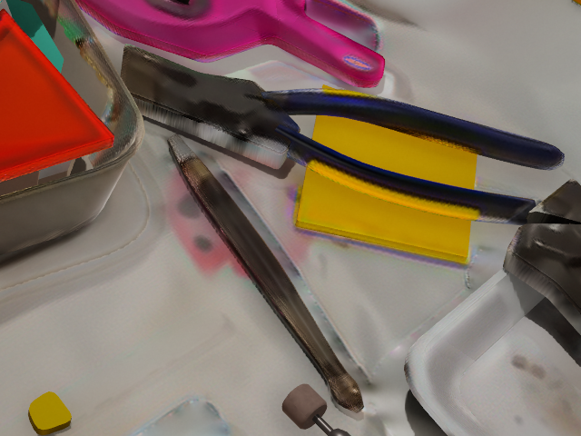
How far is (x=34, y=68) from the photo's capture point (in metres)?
0.55

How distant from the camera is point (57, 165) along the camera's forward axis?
21.64 inches

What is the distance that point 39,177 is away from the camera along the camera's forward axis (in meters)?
0.54

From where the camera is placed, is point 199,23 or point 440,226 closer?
point 440,226

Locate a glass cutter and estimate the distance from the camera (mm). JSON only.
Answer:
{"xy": [343, 385], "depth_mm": 524}

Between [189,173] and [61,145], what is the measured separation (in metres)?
0.08

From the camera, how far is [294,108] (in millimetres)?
625

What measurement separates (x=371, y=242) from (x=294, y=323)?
0.216 ft

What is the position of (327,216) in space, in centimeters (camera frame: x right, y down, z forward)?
(1.5, -0.1, 59.2)

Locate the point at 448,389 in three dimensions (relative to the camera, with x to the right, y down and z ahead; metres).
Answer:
(0.060, 0.065, 0.533)

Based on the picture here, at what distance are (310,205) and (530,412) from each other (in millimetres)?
127

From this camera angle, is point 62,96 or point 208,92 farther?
point 208,92

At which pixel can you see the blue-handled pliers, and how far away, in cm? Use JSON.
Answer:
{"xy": [241, 114], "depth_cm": 60.9}

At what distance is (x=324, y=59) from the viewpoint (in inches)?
25.72

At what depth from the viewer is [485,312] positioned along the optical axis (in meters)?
0.56

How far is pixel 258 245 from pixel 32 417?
0.12m

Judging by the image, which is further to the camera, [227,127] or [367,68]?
[367,68]

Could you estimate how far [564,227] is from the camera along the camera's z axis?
1.896 feet

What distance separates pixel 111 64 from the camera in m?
0.57
